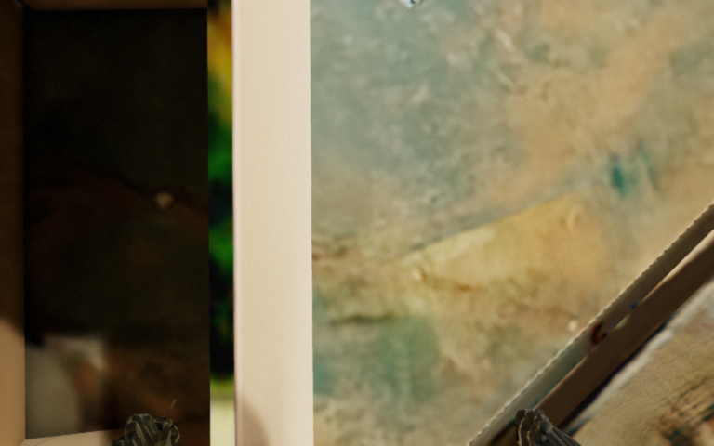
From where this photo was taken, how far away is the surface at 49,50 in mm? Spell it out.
three hundred eighty-three millimetres
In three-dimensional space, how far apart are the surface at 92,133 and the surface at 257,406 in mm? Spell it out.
three hundred thirty-seven millimetres
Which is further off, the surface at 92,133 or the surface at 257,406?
the surface at 92,133
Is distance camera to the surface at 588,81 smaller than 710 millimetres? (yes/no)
yes
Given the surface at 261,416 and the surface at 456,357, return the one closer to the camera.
the surface at 261,416
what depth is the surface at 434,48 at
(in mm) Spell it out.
four hundred eighteen millimetres
